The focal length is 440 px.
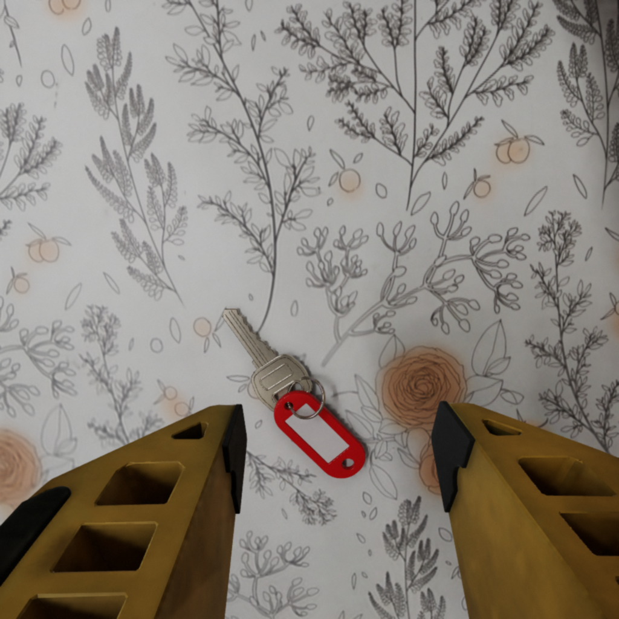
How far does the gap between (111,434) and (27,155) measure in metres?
0.127

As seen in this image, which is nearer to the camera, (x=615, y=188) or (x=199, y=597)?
(x=199, y=597)

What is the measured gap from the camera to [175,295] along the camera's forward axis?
0.192 meters

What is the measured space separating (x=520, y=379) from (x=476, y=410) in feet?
0.407

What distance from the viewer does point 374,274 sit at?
188 millimetres

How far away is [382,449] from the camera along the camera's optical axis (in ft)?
0.665

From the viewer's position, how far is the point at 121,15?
6.78 inches

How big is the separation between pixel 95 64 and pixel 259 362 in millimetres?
139

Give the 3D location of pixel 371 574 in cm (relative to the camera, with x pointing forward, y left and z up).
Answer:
(21.4, -3.0, -13.0)

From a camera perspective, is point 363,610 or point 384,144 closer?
point 384,144

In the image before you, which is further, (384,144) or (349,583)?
(349,583)

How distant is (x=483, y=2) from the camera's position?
0.169m

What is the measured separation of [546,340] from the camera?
0.629 feet

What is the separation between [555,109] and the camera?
175 millimetres

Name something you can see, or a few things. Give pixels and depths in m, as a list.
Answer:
- key (309,411): 0.195 m

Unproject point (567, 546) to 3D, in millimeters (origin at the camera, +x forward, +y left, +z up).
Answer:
(54, -32, -29)

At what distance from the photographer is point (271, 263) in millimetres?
188

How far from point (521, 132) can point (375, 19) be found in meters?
0.073
